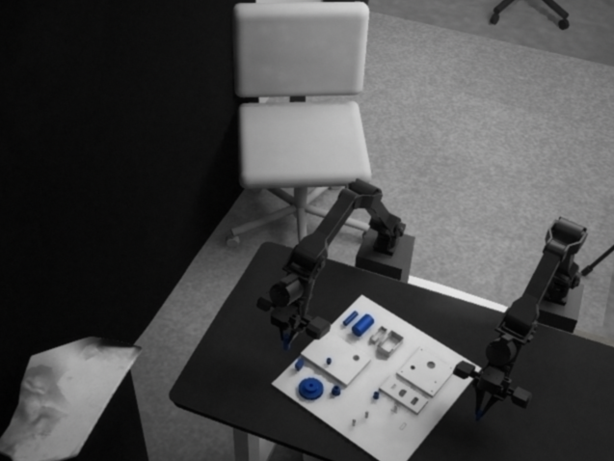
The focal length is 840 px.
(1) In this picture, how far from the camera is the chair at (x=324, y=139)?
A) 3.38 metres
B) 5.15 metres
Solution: A
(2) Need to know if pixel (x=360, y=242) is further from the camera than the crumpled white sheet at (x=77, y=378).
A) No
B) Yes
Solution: B
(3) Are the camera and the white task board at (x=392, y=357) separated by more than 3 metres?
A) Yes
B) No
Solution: B
